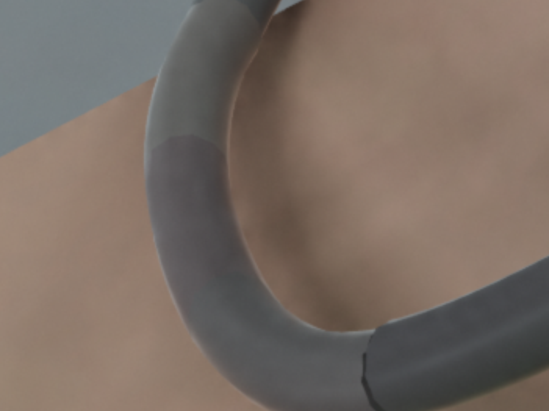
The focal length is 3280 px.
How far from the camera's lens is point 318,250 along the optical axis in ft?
1.456

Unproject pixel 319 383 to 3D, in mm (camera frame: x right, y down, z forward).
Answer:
(5, 20, 364)

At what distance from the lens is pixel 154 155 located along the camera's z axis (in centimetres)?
42.5

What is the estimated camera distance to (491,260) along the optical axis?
0.429 m

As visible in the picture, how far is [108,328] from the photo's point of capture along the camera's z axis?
1.481 ft

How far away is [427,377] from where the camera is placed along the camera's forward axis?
0.353m

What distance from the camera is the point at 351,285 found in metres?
0.438

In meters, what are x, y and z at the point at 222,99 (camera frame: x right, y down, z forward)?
(-0.007, -0.014, 0.438)

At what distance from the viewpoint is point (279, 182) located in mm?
454

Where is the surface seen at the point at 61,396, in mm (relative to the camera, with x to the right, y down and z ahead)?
(-29, 26, 448)

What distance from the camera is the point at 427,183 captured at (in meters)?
0.442

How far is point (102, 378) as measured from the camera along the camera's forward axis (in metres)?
0.447

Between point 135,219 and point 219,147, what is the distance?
0.038 m
